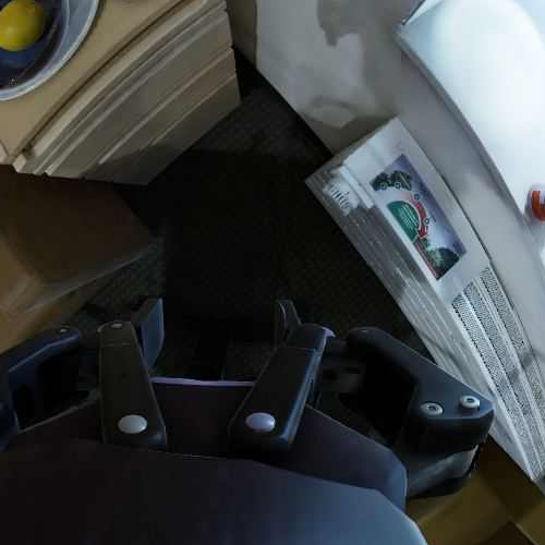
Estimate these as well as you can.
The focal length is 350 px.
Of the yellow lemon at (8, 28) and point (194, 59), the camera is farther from point (194, 59).
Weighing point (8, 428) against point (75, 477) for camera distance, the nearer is point (75, 477).
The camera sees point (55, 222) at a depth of 56.0 cm.
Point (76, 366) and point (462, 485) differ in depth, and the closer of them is point (462, 485).
